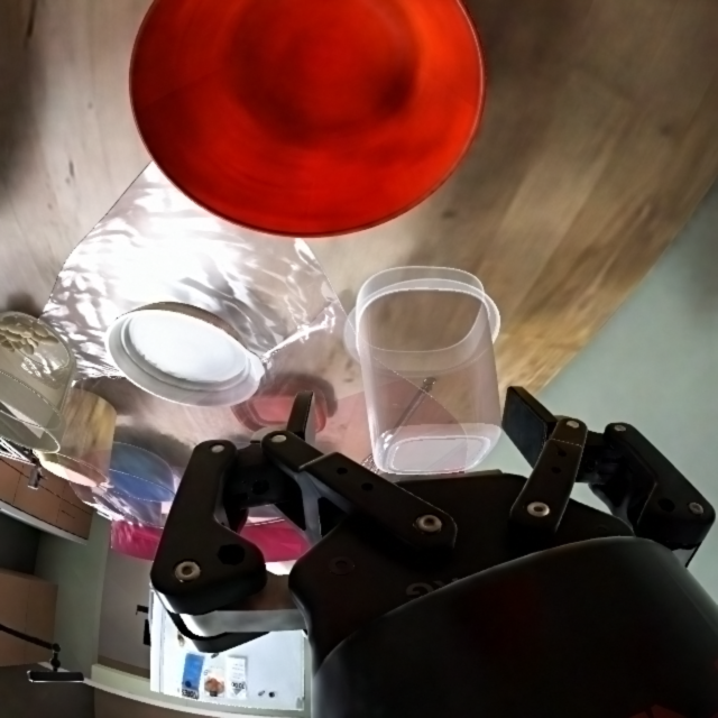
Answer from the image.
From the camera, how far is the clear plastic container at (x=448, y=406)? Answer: 5.1 inches.
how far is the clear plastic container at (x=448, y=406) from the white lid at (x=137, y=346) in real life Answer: 7.3 inches.
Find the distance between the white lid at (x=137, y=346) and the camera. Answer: 7.9 inches.
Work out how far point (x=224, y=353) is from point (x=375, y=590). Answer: 6.9 inches.
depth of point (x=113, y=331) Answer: 6.9 inches.
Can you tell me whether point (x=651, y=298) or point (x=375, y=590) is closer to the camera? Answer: Point (x=375, y=590).
